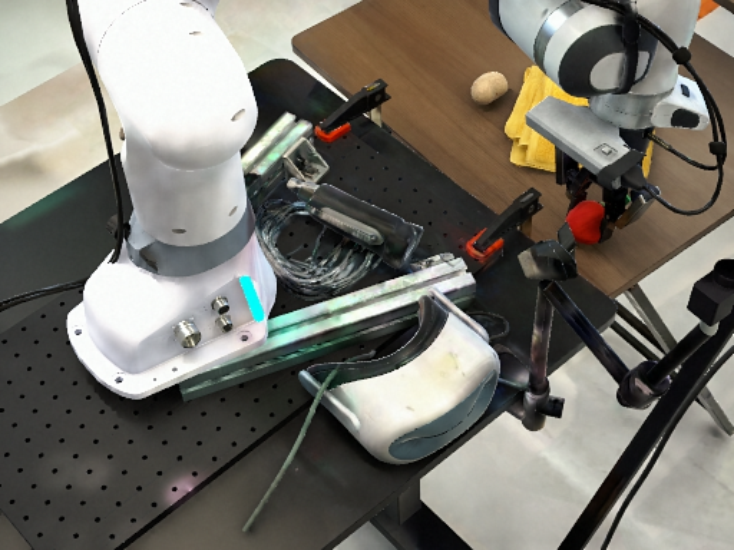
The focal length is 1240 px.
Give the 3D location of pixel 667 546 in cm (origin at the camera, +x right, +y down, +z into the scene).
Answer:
(48.8, 44.2, 202.1)

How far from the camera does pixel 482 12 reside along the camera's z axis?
1.80 metres

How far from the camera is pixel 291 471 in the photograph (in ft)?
4.09

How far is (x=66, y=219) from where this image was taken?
148.0 centimetres

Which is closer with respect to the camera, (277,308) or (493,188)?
(277,308)

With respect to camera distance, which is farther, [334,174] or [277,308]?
[334,174]

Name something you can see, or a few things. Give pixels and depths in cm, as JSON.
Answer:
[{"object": "beige potato", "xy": [488, 86], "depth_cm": 164.5}, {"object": "white headset", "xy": [465, 368], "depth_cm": 122.0}, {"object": "dark handheld controller", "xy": [349, 224], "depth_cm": 136.7}]

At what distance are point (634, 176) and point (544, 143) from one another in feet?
1.01

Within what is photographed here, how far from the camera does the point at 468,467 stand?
2127 millimetres

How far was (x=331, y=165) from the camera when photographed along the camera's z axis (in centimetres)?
150.3

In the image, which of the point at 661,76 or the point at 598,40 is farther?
the point at 661,76

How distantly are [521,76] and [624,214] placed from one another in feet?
1.17

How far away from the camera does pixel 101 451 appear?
125.8 cm

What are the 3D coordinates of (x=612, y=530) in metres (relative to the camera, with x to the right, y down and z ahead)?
(0.218, 0.227, 1.101)

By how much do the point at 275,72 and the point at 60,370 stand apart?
52.2 centimetres

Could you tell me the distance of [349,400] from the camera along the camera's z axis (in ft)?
4.00

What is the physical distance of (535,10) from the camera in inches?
50.05

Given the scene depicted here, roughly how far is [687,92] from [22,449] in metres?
0.80
